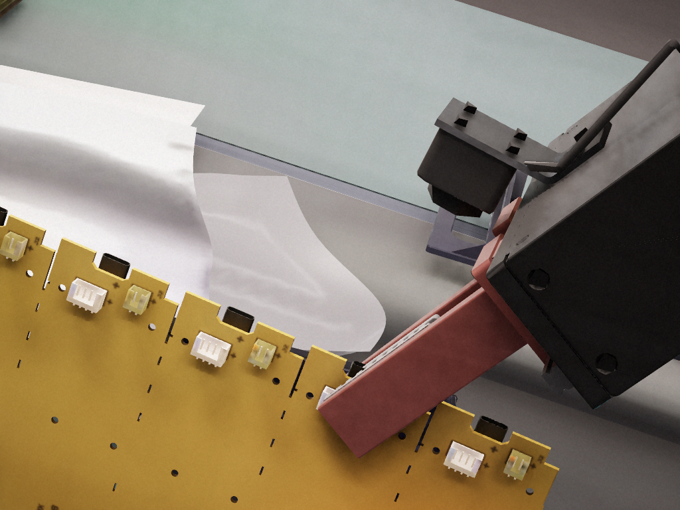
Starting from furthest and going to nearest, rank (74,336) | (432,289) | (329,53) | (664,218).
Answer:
1. (329,53)
2. (432,289)
3. (74,336)
4. (664,218)

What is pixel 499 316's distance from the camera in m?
0.515

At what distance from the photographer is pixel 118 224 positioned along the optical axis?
999 millimetres

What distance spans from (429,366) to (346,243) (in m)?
0.561

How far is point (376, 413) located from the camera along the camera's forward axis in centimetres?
53.5

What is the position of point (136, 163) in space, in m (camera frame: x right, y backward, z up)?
(-0.114, -1.042, 0.052)

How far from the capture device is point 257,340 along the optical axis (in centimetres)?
54.9

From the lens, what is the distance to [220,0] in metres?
1.490

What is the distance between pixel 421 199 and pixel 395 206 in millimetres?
28

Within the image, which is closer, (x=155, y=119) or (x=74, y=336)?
(x=74, y=336)

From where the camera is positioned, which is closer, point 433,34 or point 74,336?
point 74,336

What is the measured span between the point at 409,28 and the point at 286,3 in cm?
10.8

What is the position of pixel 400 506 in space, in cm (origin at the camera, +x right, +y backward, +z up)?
(1.8, -55.6, -7.5)

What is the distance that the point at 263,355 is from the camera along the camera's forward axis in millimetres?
551

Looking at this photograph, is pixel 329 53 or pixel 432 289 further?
pixel 329 53

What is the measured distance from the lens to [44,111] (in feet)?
3.527

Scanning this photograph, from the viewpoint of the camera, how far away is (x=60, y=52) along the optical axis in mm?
1271

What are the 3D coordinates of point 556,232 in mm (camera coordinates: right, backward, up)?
(52, -446, 5)

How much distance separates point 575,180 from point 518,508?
115 millimetres

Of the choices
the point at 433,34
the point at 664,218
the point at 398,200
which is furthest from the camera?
the point at 433,34

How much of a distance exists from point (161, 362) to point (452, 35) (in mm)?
1049

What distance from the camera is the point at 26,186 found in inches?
39.94
